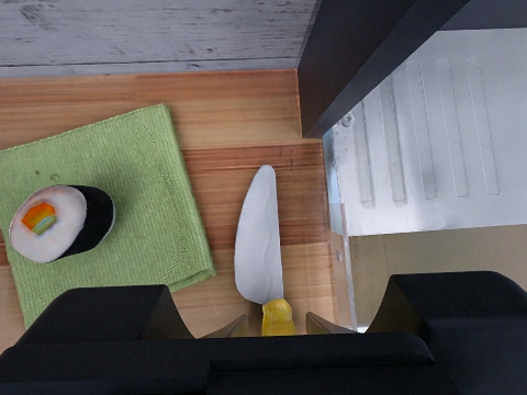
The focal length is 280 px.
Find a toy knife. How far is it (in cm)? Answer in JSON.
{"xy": [259, 247], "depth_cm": 15.3}
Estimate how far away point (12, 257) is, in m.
0.148
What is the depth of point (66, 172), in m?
0.154
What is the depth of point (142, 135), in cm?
15.8
